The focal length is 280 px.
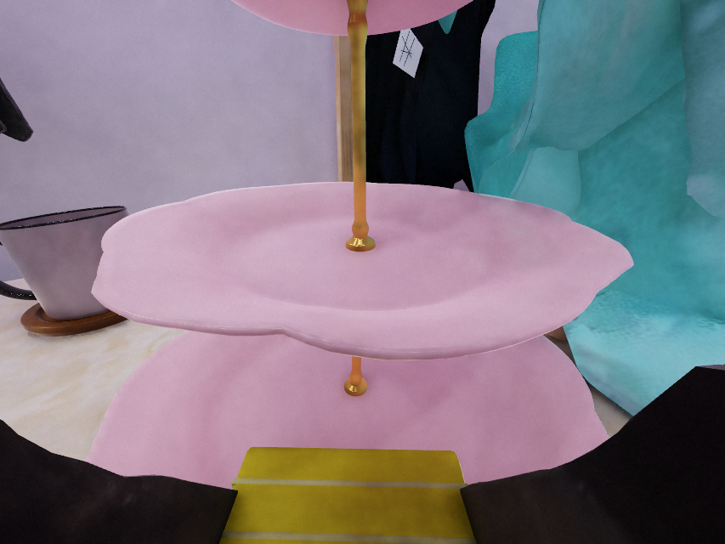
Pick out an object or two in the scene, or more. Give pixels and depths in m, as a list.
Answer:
- grey mug (48,241): 0.227 m

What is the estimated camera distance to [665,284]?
165 millimetres

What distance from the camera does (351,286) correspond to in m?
0.107

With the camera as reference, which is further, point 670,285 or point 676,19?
point 670,285

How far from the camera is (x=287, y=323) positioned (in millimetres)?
54

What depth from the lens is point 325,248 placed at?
142mm

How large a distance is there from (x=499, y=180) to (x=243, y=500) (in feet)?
0.798

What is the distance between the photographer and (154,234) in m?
0.111

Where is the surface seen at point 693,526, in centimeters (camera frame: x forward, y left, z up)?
(2.2, -2.6, -2.0)

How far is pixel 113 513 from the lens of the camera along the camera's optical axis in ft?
0.126

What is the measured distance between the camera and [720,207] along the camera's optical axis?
10.3 cm

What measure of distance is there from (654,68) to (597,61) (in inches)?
1.51

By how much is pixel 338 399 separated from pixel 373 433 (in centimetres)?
3.2

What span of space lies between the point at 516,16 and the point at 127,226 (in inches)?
23.64

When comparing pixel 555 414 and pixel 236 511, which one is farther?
pixel 555 414

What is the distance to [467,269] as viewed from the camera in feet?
0.400

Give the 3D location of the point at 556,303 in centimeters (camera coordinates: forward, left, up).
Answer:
(6.3, -4.4, -0.7)
